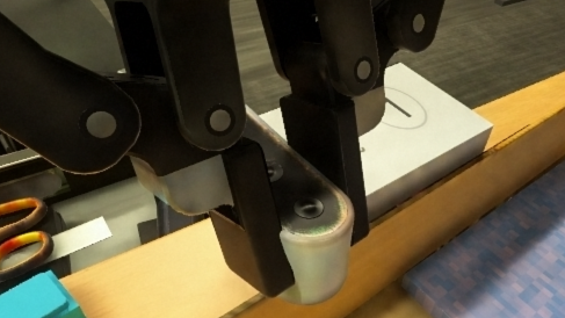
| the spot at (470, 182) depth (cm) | 26.4 |
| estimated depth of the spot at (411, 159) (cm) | 23.3 |
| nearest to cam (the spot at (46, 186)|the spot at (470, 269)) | spot at (470, 269) |
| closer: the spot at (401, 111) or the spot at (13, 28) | spot at (13, 28) |
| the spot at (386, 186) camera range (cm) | 22.0 |
